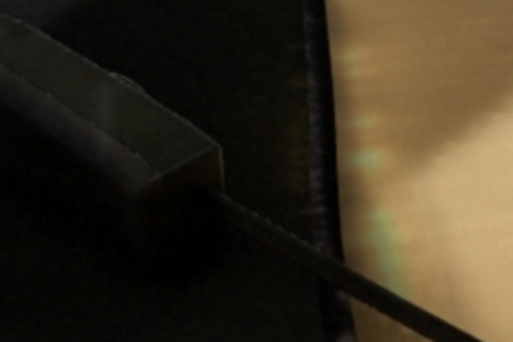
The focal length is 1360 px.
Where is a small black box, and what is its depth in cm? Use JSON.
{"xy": [110, 184], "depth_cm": 19.1}
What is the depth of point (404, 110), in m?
0.234
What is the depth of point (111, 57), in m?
0.245
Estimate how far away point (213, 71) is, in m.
0.239
